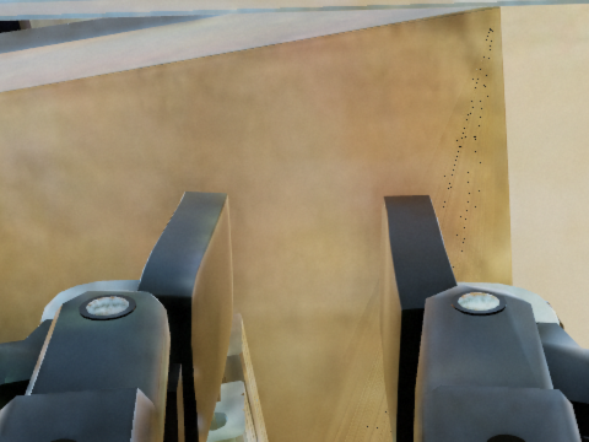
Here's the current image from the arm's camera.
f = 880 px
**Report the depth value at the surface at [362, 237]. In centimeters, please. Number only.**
16.8

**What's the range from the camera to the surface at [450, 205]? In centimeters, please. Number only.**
16.6

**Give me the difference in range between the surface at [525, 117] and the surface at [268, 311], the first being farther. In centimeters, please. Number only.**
86.1

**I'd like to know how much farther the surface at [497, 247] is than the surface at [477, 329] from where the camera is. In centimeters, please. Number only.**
8.5

